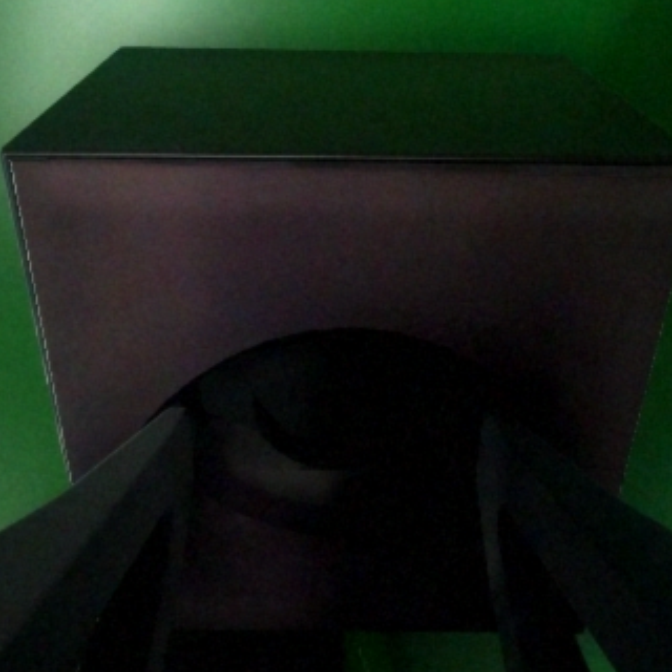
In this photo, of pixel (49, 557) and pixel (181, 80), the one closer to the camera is pixel (49, 557).
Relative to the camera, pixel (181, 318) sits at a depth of ten centimetres.
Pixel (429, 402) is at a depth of thirteen centimetres.
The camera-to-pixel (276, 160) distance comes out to nine centimetres.
